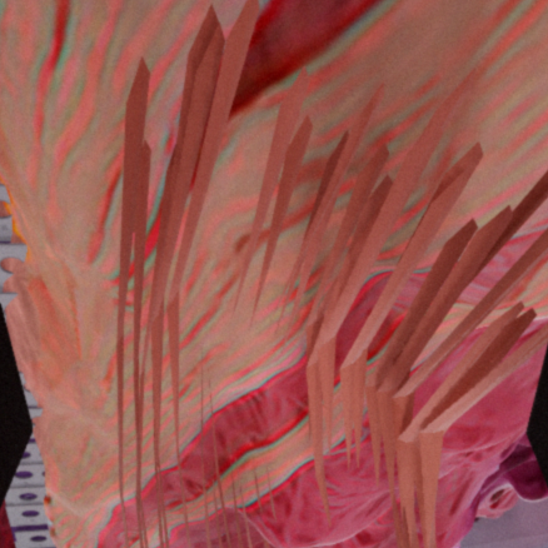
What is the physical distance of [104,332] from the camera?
10.24 inches

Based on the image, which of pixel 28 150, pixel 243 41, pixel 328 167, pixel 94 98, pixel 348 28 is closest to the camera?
pixel 243 41

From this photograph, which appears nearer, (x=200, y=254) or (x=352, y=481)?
(x=200, y=254)

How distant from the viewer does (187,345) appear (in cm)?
24.4

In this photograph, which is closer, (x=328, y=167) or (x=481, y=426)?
(x=328, y=167)

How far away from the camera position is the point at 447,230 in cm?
17.3

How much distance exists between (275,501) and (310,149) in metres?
0.174

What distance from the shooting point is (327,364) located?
0.192 m

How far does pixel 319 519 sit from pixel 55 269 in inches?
5.99

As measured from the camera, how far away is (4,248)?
26.4cm

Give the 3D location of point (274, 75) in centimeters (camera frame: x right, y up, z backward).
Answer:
(0.0, 4.8, -17.5)

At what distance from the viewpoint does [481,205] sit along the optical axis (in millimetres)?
165

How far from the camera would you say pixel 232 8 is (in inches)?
6.70

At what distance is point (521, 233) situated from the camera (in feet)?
0.554

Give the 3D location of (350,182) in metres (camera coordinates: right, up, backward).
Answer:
(0.019, 0.023, -0.176)

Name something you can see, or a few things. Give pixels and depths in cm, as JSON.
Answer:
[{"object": "large orange thread skein", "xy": [474, 379], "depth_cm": 13.6}]

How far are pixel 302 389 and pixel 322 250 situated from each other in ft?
0.239

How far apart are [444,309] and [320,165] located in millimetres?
61
